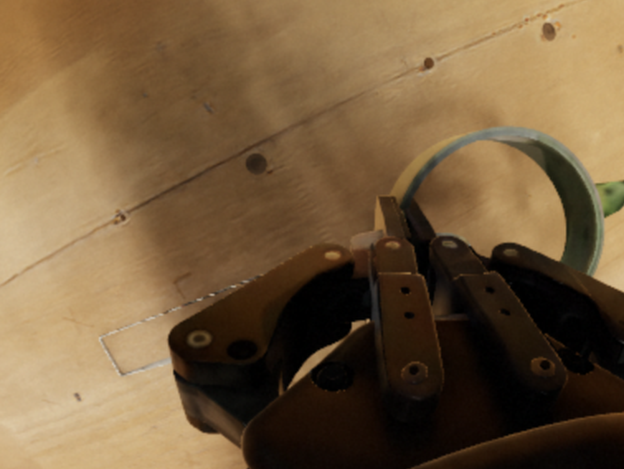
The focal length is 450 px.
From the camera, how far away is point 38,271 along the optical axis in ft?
0.672

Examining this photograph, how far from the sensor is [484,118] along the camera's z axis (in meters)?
0.197

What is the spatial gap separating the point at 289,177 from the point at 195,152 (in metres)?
0.044

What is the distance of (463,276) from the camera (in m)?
0.106

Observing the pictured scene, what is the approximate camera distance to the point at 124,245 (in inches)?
8.00

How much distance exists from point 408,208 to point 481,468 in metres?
0.123

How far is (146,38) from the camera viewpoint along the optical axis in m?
0.181

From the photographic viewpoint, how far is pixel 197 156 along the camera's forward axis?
0.195 metres

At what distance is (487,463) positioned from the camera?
4.1 cm

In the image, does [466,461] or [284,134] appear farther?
[284,134]

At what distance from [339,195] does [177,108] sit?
8.3cm

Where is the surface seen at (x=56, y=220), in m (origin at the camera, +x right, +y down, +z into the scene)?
(-0.126, -0.005, 0.199)

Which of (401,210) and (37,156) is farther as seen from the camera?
(37,156)

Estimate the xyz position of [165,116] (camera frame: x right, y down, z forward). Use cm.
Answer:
(-6.6, -5.2, 19.0)

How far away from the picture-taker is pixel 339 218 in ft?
0.672

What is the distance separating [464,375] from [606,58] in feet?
0.669

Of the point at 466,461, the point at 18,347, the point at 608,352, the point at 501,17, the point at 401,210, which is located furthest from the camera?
the point at 18,347
